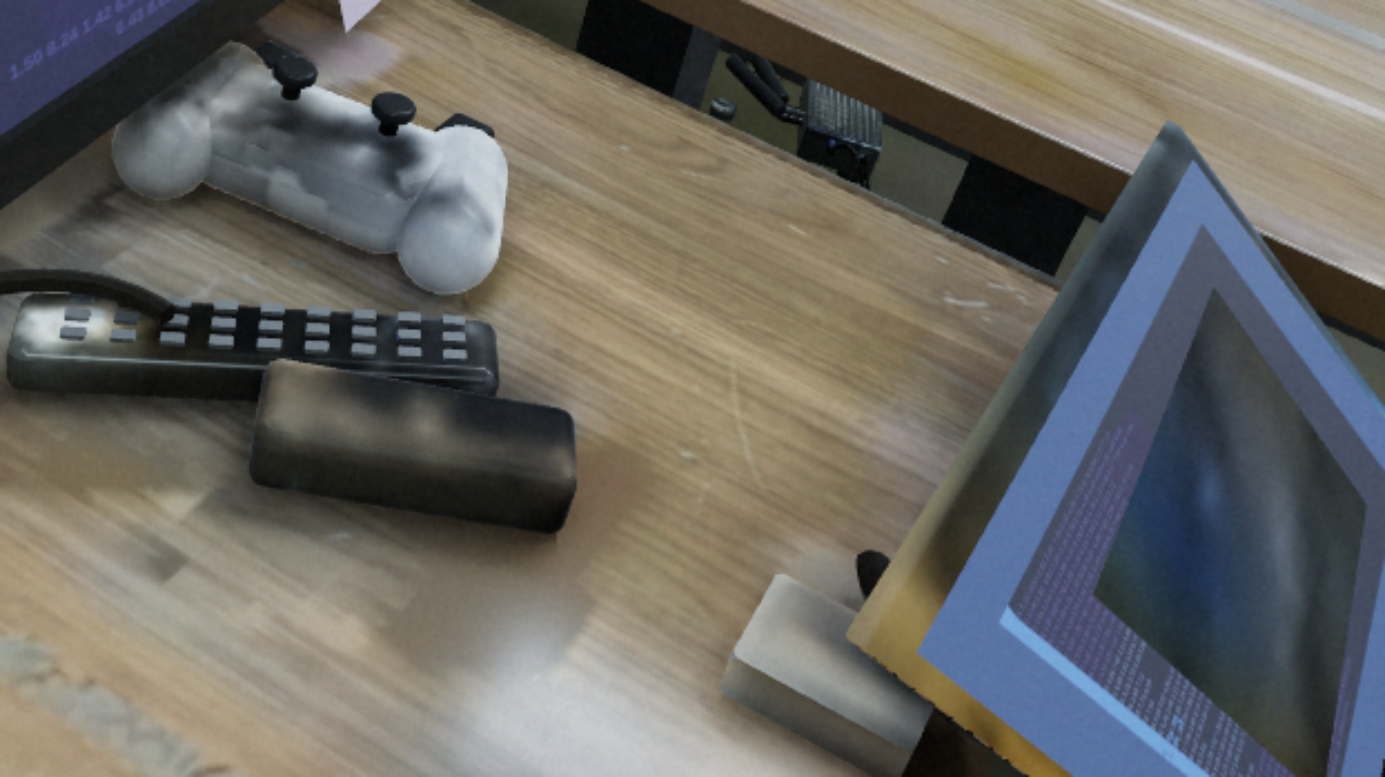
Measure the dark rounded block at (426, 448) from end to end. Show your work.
True span ~ 10.6 cm
Edge pixels: (256, 419), (576, 474)
Span in pixels = sqrt((576 - 256)**2 + (474 - 419)**2) = 325 px
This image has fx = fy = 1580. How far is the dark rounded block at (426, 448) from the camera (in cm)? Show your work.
Distance from the camera = focal length * true span / span in pixels = 1580 * 10.6 / 325 = 51.5 cm
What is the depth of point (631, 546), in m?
0.54
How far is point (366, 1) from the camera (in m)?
0.74
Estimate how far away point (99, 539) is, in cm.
49.3
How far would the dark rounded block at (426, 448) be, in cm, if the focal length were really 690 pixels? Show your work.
Distance from the camera = focal length * true span / span in pixels = 690 * 10.6 / 325 = 22.5 cm
